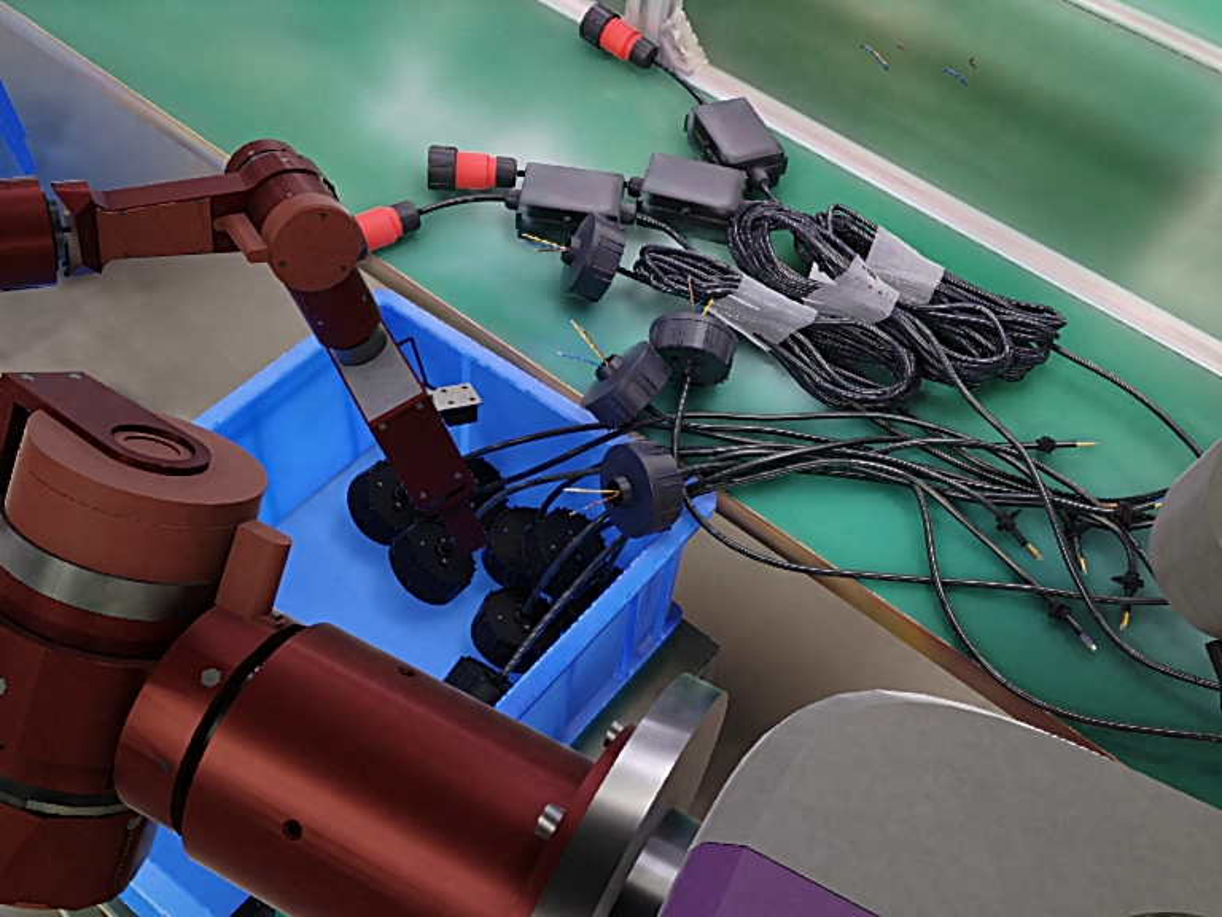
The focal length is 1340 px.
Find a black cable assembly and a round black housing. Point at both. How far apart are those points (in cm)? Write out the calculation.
Black cable assembly: pixel (576, 195), depth ≈ 116.3 cm
Round black housing: pixel (653, 507), depth ≈ 95.6 cm
Offset in the image plane ≈ 27.0 cm
Depth offset = 116.3 - 95.6 = 20.7 cm
Straight-line distance = sqrt(offset in the image plane^2 + depth offset^2) = sqrt(27.0^2 + 20.7^2) = 34.0 cm
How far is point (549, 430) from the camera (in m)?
1.053
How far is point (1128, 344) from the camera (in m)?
1.166
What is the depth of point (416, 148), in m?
1.250
